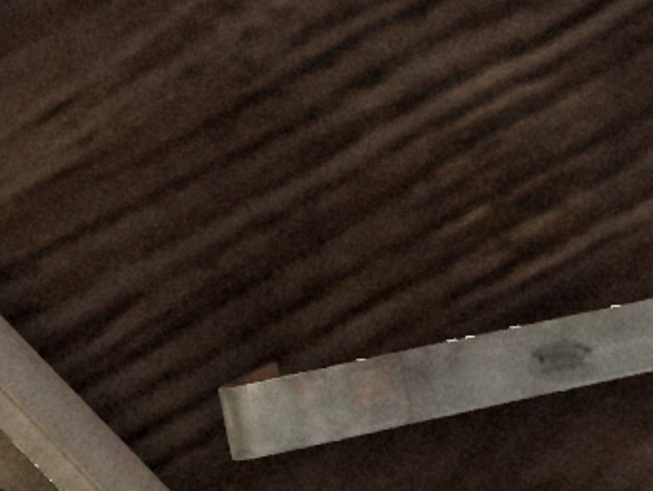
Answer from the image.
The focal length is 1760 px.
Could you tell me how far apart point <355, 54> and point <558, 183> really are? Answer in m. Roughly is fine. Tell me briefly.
Best guess: 0.05m.

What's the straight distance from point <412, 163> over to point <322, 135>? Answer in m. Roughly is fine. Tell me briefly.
Roughly 0.02m in a straight line.

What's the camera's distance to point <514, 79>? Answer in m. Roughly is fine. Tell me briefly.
Maybe 0.34m.

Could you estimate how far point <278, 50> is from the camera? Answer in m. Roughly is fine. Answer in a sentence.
It's roughly 0.33m from the lens.

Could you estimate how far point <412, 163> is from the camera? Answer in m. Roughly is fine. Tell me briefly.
Somewhere near 0.34m.

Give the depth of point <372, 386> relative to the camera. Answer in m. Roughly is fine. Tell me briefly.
Around 0.29m.

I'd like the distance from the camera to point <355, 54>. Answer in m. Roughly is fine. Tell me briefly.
Roughly 0.34m.

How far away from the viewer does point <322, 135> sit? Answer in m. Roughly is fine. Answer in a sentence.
The depth is 0.34m.

